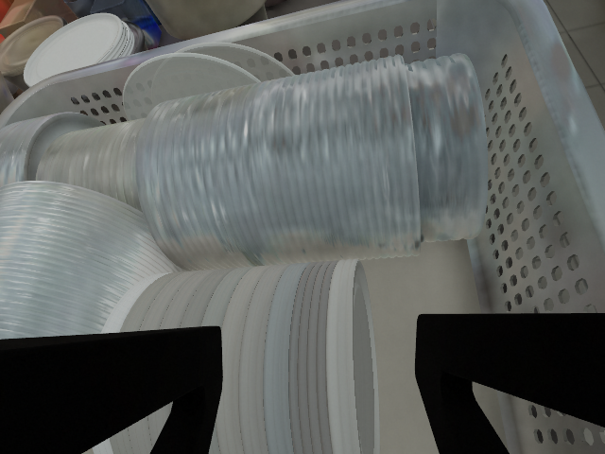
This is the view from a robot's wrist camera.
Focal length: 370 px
does the surface at (454, 138) sit closer to the lens than the surface at (82, 183) does
(A) No (B) Yes
(B) Yes
How far away does the surface at (368, 81) sit from the point where this was shot?
(A) 0.210 m (B) 0.326 m (C) 0.506 m
(A) 0.210 m
Of the surface at (211, 120) and the surface at (15, 143), which is a longer way from the camera?
(A) the surface at (211, 120) (B) the surface at (15, 143)
(B) the surface at (15, 143)
I need to know: is the surface at (405, 427) over 0.12 m from the camera?
(A) No (B) Yes
(B) Yes
I want to know how far the surface at (211, 120) is from the surface at (82, 183).
(A) 0.111 m (B) 0.230 m
(A) 0.111 m
